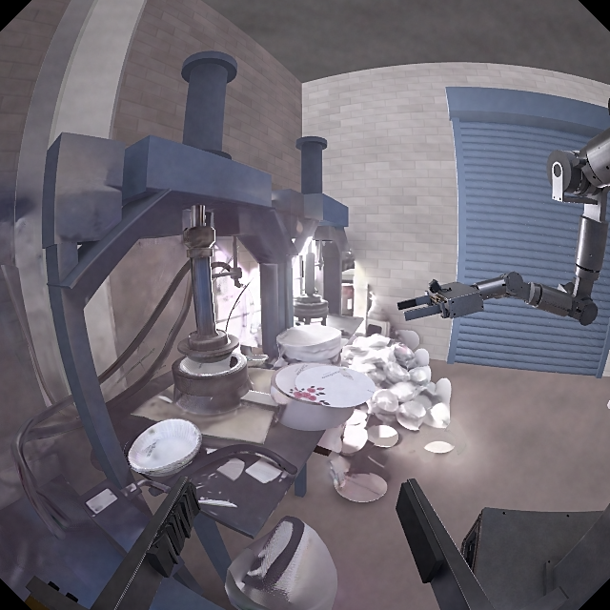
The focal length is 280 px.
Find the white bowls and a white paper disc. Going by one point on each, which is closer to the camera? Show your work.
White bowls: pixel (414, 408), depth ≈ 150.7 cm
White paper disc: pixel (345, 393), depth ≈ 62.5 cm
Depths: 62.5 < 150.7
Answer: white paper disc
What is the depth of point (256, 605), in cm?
30.4
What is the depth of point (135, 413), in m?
0.573
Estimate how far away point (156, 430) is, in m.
0.524
